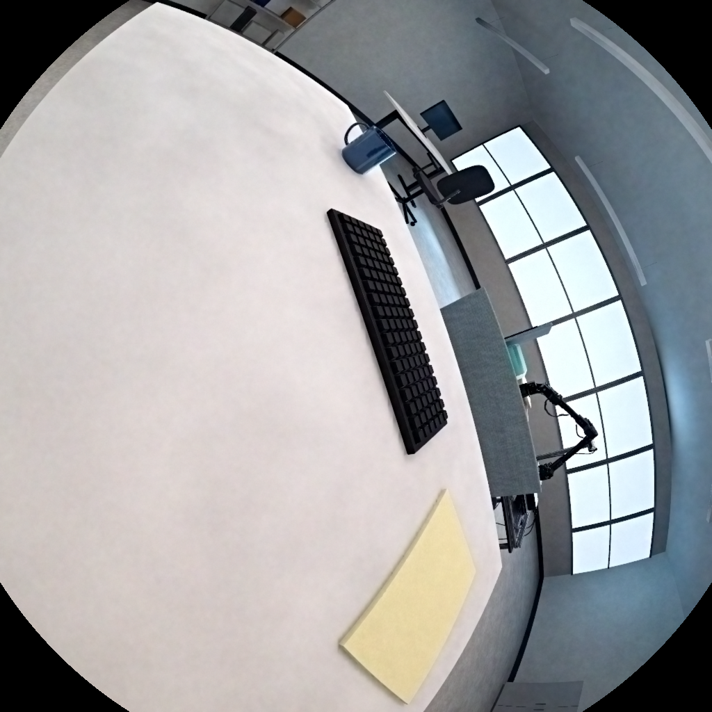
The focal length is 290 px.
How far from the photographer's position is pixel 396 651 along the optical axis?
209mm

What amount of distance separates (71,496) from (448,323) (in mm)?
878

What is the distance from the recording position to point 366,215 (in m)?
0.499

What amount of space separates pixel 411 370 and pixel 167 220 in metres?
0.343

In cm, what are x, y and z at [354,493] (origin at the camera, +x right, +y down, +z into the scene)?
(-0.1, 13.7, 26.8)

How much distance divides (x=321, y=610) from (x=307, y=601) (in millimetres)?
21

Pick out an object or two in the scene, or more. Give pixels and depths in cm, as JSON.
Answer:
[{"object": "black computer keyboard", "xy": [374, 302], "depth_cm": 37.5}, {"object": "mug", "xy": [353, 154], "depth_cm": 50.7}]

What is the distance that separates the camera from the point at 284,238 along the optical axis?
0.306m

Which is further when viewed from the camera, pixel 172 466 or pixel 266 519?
pixel 266 519

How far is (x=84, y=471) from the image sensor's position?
0.106 m

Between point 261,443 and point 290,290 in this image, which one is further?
point 290,290

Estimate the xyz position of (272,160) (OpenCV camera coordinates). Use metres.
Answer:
(-0.117, -0.277, 0.335)

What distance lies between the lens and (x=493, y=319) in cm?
72.3

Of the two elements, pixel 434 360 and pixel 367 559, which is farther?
pixel 434 360

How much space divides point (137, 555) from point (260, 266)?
0.263 meters

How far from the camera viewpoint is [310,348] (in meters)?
0.287

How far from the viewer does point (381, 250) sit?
1.459 feet

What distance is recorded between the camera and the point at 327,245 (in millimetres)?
369
